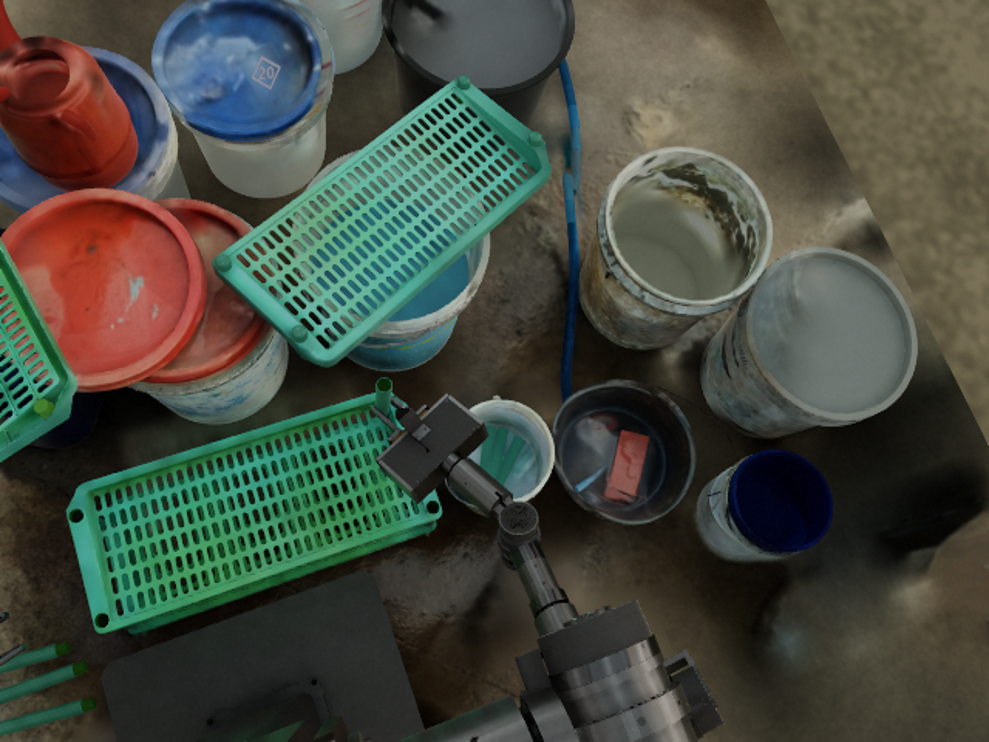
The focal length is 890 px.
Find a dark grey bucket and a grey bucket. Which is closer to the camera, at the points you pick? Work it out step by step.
Dark grey bucket: pixel (604, 405), depth ~ 170.1 cm
Grey bucket: pixel (830, 367), depth ~ 153.3 cm
Comparison: 153.3 < 170.1
Closer: grey bucket
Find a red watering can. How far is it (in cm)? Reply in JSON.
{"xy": [53, 132], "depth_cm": 121.0}
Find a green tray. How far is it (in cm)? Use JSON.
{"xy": [14, 436], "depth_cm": 120.9}
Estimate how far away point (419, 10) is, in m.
1.742
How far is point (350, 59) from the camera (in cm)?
188.0
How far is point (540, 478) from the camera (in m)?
1.634
